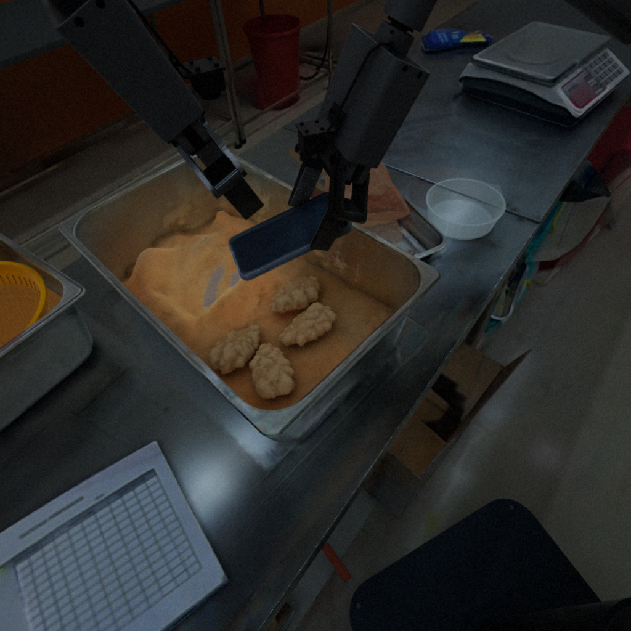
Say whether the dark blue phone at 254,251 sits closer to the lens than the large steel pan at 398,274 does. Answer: yes
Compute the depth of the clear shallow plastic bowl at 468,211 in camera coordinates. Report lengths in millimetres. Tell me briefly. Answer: I'd estimate 869 mm.
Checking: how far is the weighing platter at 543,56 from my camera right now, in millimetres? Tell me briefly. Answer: Depth: 1084 mm.
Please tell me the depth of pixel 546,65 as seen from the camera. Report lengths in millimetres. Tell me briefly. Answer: Close to 1051 mm.
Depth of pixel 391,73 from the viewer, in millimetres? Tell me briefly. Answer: 348 mm.
